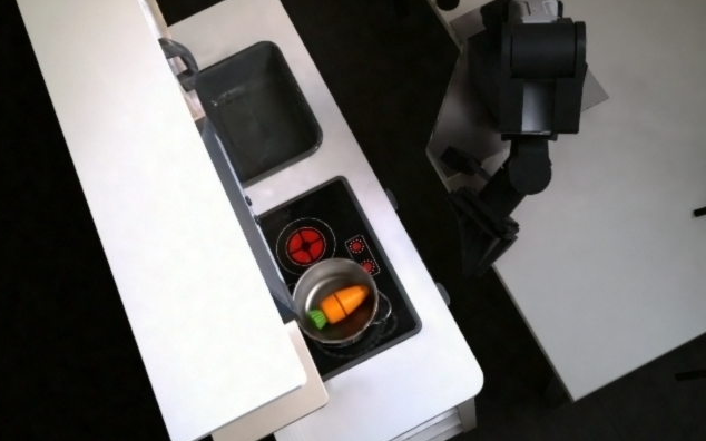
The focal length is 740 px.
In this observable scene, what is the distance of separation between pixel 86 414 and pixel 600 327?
1.139m

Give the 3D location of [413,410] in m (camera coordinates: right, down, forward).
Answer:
(0.083, 0.259, 1.004)

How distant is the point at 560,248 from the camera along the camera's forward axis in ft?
3.853

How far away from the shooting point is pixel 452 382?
1.009 metres

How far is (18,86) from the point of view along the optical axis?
2021mm

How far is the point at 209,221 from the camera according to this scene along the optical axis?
27.87 inches

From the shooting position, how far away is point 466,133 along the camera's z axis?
49.97 inches

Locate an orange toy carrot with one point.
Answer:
[352,299]

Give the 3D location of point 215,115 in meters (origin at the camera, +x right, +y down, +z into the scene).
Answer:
(-0.240, -0.183, 1.296)

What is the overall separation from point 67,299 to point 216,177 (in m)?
1.196

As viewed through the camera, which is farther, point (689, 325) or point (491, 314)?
point (491, 314)

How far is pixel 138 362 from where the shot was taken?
66.11 inches

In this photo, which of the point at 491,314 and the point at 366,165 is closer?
the point at 366,165

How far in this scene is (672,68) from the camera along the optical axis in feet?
4.121

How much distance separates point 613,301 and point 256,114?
667 millimetres

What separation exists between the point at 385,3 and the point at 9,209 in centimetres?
109.2

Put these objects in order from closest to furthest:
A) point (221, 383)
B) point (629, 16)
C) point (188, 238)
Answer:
point (221, 383) < point (188, 238) < point (629, 16)

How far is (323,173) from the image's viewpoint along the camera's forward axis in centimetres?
115.7
